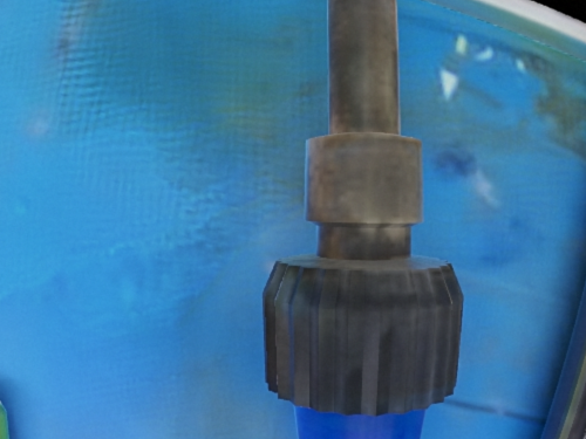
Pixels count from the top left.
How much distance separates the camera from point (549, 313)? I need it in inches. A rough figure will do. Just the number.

3

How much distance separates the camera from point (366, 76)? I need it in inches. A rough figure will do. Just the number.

2

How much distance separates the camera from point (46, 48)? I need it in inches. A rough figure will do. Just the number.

3

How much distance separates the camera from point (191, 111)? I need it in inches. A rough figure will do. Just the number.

3

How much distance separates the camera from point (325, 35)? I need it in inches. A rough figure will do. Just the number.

3

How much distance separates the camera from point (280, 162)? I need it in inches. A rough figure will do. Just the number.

3

